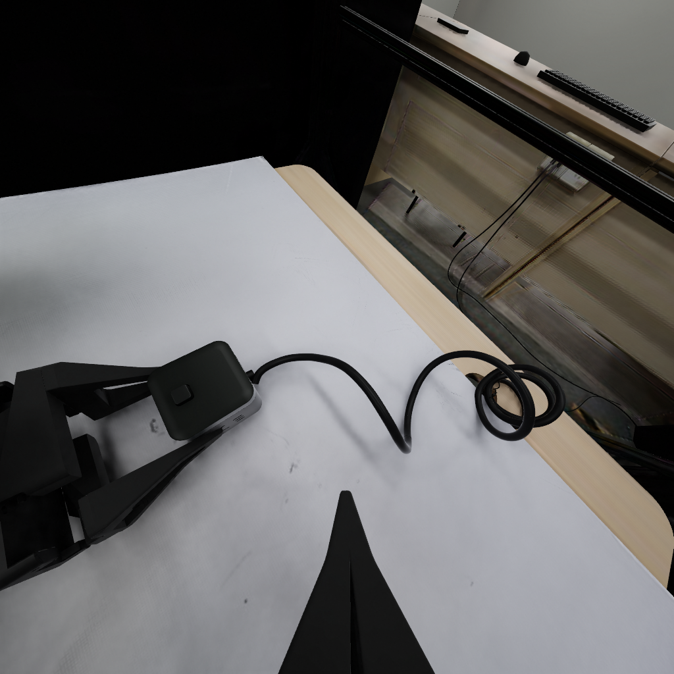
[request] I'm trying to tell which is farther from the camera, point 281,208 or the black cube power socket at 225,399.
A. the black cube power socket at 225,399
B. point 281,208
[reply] B
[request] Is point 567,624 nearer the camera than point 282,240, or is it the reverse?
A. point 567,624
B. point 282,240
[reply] A
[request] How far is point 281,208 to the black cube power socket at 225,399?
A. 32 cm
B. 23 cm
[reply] A
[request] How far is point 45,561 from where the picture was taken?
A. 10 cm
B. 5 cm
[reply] A
